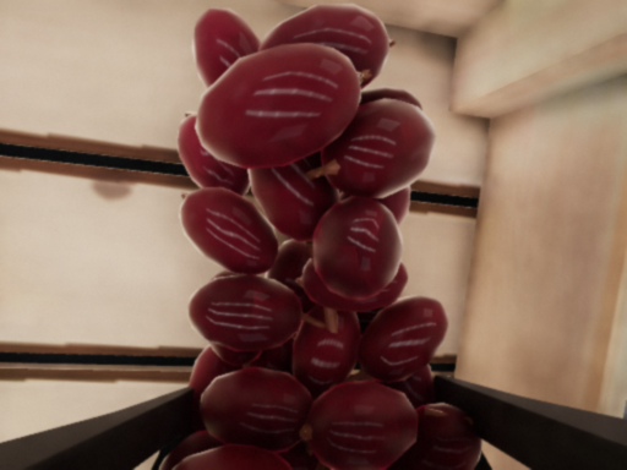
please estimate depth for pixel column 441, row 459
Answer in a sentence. It's about 77 millimeters away.
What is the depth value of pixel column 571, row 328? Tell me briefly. About 100 millimeters.
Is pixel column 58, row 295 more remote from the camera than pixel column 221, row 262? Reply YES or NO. YES
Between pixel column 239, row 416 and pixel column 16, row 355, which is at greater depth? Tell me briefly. pixel column 16, row 355
